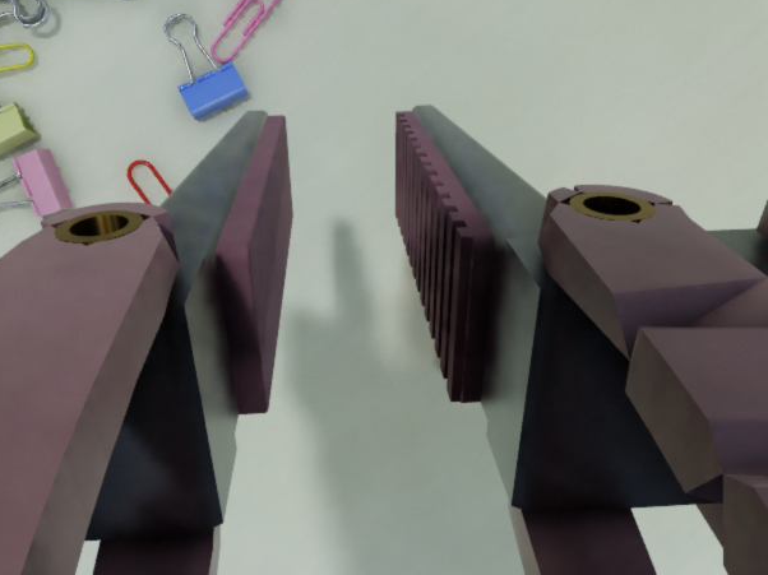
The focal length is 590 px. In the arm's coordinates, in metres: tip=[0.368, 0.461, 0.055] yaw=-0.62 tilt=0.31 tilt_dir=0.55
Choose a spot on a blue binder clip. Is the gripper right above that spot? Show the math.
Blue binder clip: pixel (227, 83)
Going straight down, the gripper lands at: (302, 167)
Gap right in the image ≈ -0.023 m
Gap up in the image ≈ 0.027 m
Image right, in the arm's axes = (cos(yaw), sin(yaw)) = (cos(-0.62), sin(-0.62)) = (0.814, -0.581)
Image up, in the arm's axes = (-sin(yaw), cos(yaw)) = (0.581, 0.814)
Move = gap right × image right + gap up × image up = -0.023 × (0.814, -0.581) + 0.027 × (0.581, 0.814) = (-0.003, 0.035) m
Target = tip + move = (0.368, 0.461) + (-0.003, 0.035) = (0.365, 0.496) m
Length of the move = √((-0.003)² + 0.035²) = 0.035 m
Lined up (within 0.02 m)? 0.035 ≥ 0.02, so no
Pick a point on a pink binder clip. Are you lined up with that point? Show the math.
Pink binder clip: pixel (46, 181)
Going straight down, the gripper lands at: (302, 167)
Gap right in the image ≈ -0.080 m
Gap up in the image ≈ -0.002 m
Image right, in the arm's axes = (cos(yaw), sin(yaw)) = (cos(-0.62), sin(-0.62)) = (0.814, -0.581)
Image up, in the arm's axes = (-sin(yaw), cos(yaw)) = (0.581, 0.814)
Move = gap right × image right + gap up × image up = -0.080 × (0.814, -0.581) + (-0.002) × (0.581, 0.814) = (-0.066, 0.045) m
Target = tip + move = (0.368, 0.461) + (-0.066, 0.045) = (0.302, 0.506) m
Length of the move = √((-0.066)² + 0.045²) = 0.080 m
Lined up (within 0.02 m)? 0.080 ≥ 0.02, so no
